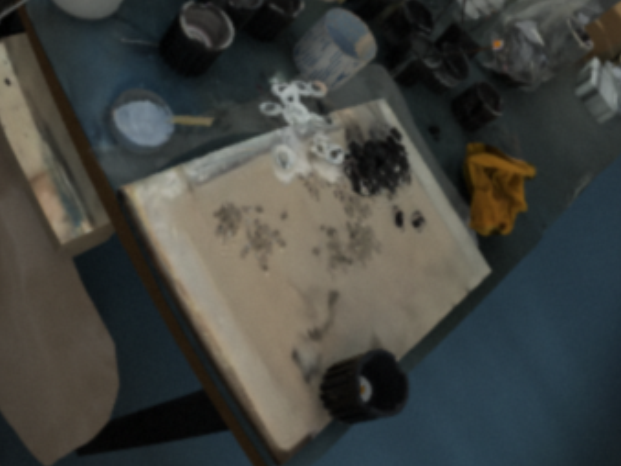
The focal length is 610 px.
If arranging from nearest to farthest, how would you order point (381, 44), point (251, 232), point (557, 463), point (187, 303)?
point (187, 303) < point (251, 232) < point (381, 44) < point (557, 463)

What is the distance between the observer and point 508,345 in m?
1.888

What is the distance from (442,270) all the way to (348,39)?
306 mm

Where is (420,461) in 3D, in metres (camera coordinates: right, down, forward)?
(0.277, 0.603, 1.502)

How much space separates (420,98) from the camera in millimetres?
829

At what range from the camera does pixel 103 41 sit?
0.551 meters

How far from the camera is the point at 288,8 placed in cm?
67.8

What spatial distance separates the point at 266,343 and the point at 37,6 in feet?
1.258

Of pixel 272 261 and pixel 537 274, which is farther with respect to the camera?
pixel 537 274

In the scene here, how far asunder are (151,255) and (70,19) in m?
0.249

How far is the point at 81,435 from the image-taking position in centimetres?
49.2

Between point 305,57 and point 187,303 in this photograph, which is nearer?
point 187,303

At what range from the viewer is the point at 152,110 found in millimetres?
539

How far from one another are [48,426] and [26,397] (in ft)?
0.102

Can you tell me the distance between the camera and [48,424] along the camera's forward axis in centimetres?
47.9

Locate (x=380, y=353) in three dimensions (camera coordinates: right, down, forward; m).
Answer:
(0.060, 0.106, 0.524)

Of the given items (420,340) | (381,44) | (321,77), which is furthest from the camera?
(381,44)

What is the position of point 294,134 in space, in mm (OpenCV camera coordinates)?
(-18, -103, 634)

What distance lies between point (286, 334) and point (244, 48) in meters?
0.326

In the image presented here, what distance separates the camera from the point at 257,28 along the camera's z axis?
66.1 cm

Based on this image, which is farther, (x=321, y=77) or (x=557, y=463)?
(x=557, y=463)

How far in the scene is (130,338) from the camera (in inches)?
47.29

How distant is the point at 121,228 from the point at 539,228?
0.634 meters
